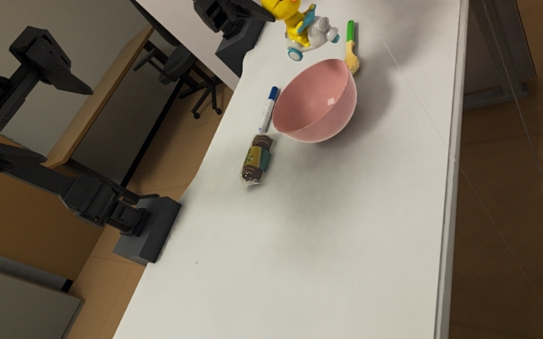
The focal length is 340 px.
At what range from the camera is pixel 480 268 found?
3.241ft

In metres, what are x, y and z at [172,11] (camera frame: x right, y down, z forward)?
(-0.421, -0.668, 1.441)

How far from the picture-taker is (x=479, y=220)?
1.060 metres

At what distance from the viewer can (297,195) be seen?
0.545 m

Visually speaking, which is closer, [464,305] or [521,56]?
[464,305]

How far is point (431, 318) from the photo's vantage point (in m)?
0.328

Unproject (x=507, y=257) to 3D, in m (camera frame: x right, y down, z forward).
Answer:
(0.664, 0.247, 0.960)

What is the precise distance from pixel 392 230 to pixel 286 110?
0.292 metres

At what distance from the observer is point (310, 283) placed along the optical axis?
440mm

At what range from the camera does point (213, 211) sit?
2.239ft

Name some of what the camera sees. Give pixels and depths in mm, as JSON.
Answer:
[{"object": "pasta fork", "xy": [354, 64], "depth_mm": 627}, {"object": "chocolate snack pack", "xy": [262, 146], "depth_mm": 643}, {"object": "yellow duck toy", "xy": [303, 28], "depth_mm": 479}, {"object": "pink bowl", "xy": [316, 101], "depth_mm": 613}]

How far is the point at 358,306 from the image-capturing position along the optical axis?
0.381m

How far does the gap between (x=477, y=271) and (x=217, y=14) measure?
3.239ft

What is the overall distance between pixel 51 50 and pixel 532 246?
1.165m

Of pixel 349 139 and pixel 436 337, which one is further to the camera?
pixel 349 139

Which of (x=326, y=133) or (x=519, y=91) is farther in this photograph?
(x=519, y=91)

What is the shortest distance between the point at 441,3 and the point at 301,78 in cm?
25.8

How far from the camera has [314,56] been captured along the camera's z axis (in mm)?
748
